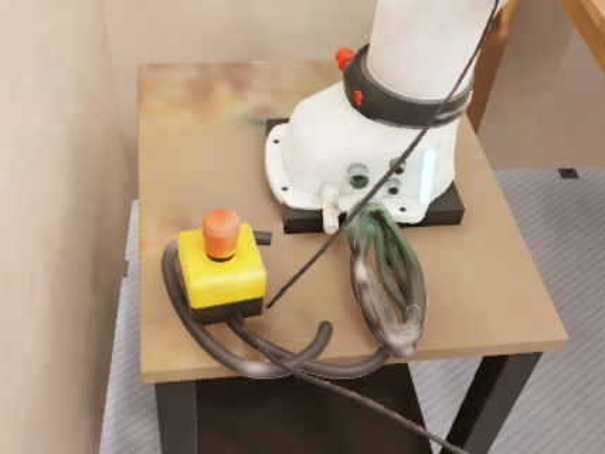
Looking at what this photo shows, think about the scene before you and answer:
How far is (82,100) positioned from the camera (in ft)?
3.581

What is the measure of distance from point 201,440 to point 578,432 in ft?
2.276

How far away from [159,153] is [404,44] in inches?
13.25

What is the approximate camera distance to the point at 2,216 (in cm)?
68.9

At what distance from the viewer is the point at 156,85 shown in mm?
1013

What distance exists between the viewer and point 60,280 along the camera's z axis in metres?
0.939

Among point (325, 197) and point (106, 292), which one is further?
point (106, 292)

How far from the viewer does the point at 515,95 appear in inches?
64.17

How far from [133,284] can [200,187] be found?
26.63 inches

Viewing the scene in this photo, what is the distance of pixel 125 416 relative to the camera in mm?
1319

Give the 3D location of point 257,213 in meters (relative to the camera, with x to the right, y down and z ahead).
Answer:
(-0.051, -0.015, 0.871)

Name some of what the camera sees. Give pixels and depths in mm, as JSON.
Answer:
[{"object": "emergency stop button", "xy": [227, 248], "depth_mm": 717}]

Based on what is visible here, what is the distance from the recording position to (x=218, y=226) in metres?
0.704

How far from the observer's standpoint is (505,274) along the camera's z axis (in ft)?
2.757

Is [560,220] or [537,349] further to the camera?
[560,220]

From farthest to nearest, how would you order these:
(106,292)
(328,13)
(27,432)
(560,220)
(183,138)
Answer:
1. (560,220)
2. (328,13)
3. (106,292)
4. (183,138)
5. (27,432)

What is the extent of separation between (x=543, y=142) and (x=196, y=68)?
98.3cm

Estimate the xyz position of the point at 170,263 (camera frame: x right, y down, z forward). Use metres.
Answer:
(-0.136, 0.037, 0.798)
